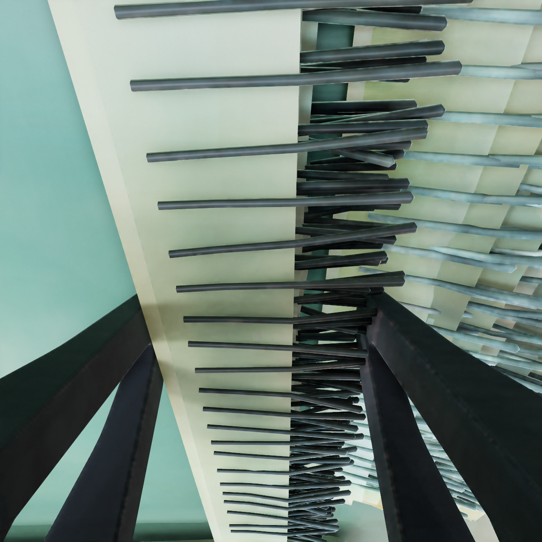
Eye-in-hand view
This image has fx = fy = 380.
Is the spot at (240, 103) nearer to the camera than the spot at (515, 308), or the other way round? The spot at (240, 103).
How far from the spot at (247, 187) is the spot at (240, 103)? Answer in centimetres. About 1.3 cm.
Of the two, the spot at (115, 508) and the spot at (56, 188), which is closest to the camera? The spot at (115, 508).
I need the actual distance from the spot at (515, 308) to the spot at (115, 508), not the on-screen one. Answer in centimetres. About 11.1 cm.
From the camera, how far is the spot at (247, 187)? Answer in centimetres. About 6.1 cm.
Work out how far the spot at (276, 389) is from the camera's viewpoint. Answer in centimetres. About 9.4 cm.
